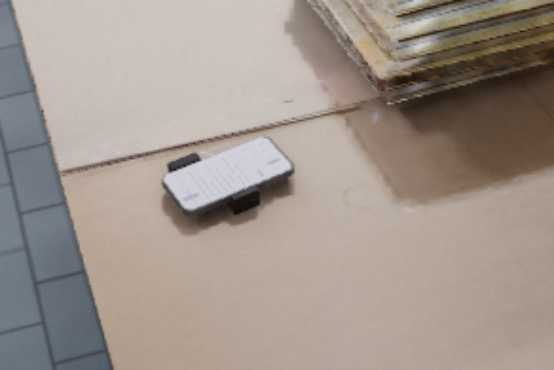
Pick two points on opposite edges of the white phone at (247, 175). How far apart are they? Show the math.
True span ≈ 13.7 cm
Opposite edges: (169, 194), (293, 165)
Span in pixels = √((293 - 169)² + (194 - 165)²) = 127 px
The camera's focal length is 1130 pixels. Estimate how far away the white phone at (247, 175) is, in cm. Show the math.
Depth = focal length · true span / span in pixels = 1130 · 13.7 / 127 = 121.9 cm
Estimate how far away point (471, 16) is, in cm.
120.4
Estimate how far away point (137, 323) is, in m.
1.085
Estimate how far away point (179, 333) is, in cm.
107.0
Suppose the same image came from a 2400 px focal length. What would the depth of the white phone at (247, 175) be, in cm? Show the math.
Depth = focal length · true span / span in pixels = 2400 · 13.7 / 127 = 258.9 cm
